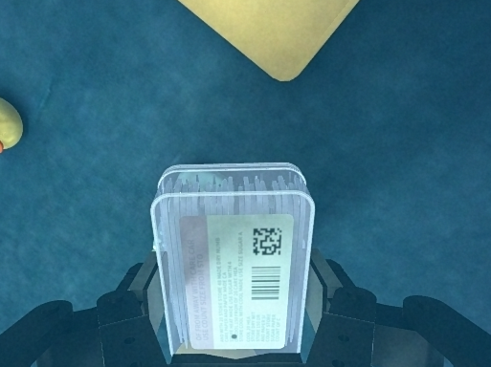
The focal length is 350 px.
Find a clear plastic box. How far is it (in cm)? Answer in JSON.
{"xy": [258, 242], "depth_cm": 12.7}
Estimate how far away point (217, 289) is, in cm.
13.7
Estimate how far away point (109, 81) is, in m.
0.194
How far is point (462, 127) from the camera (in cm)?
14.8
